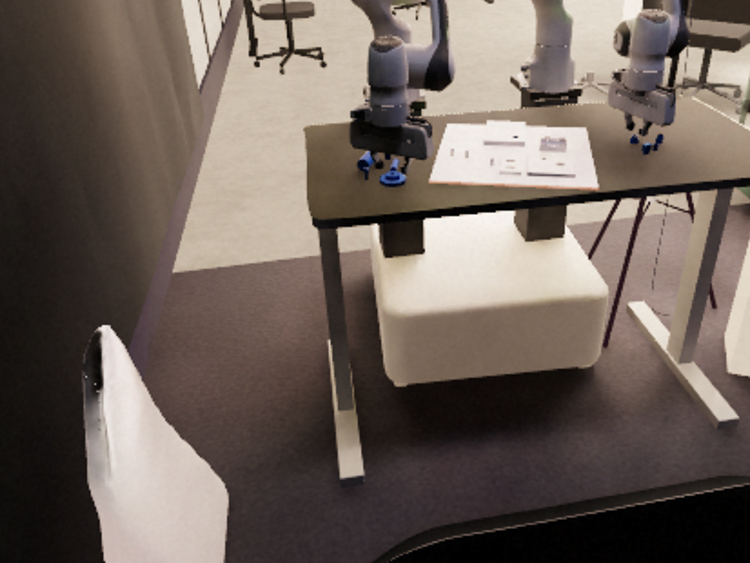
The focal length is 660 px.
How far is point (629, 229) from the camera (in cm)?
303.5
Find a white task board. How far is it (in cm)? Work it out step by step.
Position in the image: (545, 166)
Opposite edges: (437, 151), (591, 157)
Size in the image = √((591 − 437)² + (157 − 151)²) = 154 px
Physical size ≈ 38.3 cm
Distance from the camera = focal length × physical size / size in the image = 660 × 38.3 / 154 = 164.1 cm
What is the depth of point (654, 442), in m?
1.93
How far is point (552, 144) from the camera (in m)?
1.69
